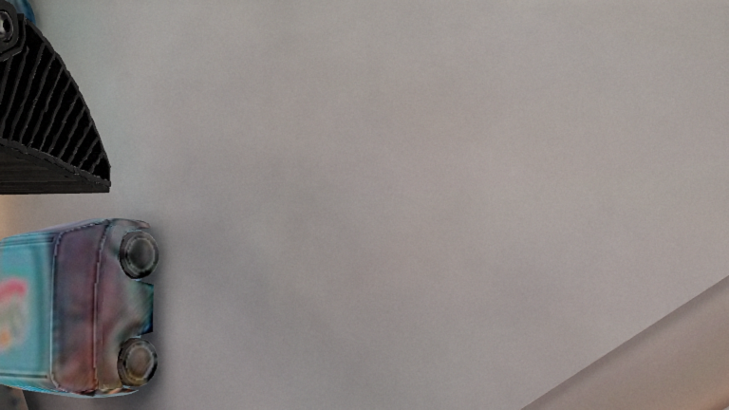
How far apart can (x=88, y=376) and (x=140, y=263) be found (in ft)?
0.092

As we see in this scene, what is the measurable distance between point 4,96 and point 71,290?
0.057 metres

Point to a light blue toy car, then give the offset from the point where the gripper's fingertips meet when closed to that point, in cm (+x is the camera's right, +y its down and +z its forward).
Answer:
[60,302], offset (0.2, -0.1, -0.2)

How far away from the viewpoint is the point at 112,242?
0.201 meters

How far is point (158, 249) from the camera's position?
211 millimetres

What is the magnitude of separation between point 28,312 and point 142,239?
3.0 centimetres

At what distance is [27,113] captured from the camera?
0.518 feet

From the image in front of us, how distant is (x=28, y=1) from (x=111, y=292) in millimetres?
104

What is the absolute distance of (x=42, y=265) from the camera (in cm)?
19.2

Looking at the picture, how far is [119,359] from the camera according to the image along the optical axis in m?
0.200

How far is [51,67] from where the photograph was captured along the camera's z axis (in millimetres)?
170

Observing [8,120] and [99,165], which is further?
[99,165]

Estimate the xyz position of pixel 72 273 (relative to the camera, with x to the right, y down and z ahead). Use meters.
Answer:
(-0.065, 0.015, 0.195)

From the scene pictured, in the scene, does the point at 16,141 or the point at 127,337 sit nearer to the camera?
the point at 16,141

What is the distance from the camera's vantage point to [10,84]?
15.3 cm

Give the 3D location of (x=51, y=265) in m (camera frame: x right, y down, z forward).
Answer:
(-0.068, 0.013, 0.191)

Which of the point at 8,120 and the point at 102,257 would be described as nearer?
the point at 8,120

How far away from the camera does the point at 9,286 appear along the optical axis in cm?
19.8
